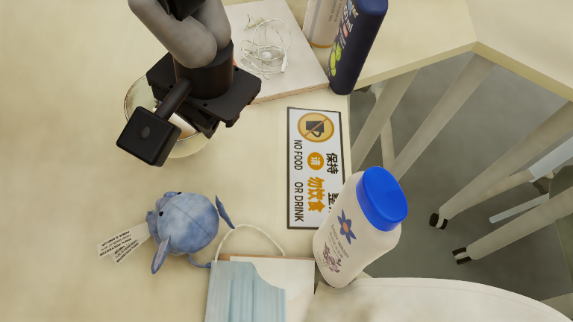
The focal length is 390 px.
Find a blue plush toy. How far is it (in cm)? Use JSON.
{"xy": [189, 227], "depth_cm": 40.8}
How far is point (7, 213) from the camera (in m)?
0.474
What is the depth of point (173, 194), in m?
0.476
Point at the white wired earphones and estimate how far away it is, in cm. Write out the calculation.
Location: (259, 21)
Opposite edges: (240, 42), (286, 51)
Size in pixels = sqrt((286 - 240)**2 + (51 - 42)**2) = 47 px
Actual size ~ 7.4 cm
Depth = focal length * actual size / size in pixels = 390 * 7.4 / 47 = 61.4 cm
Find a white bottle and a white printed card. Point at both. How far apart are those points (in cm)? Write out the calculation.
White bottle: pixel (348, 243), depth ~ 37.2 cm
White printed card: pixel (316, 189), depth ~ 54.4 cm
Offset in the image plane ~ 4.3 cm
Depth offset = 54.4 - 37.2 = 17.2 cm
Straight-line distance = sqrt(offset in the image plane**2 + depth offset**2) = sqrt(4.3**2 + 17.2**2) = 17.7 cm
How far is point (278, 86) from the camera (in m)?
0.611
